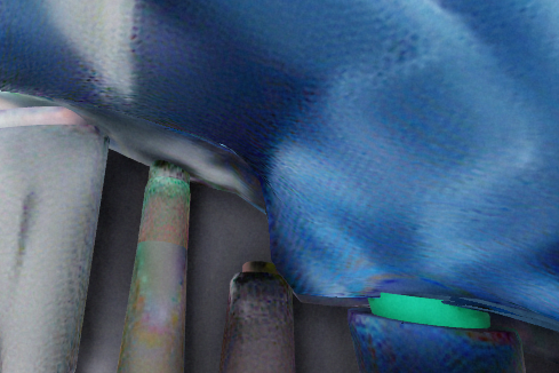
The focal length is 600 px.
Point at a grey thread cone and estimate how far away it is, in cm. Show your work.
Location: (9, 164)
Endpoints: (19, 107), (77, 355)
Size in pixels = sqrt((77 - 19)^2 + (355 - 107)^2) = 255 px
Actual size: about 9.8 cm
Depth = focal length * actual size / size in pixels = 600 * 9.8 / 255 = 23.1 cm
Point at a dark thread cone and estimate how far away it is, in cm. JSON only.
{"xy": [255, 312], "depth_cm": 22.0}
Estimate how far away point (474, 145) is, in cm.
16.2
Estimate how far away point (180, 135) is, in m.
0.22
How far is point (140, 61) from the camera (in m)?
0.21
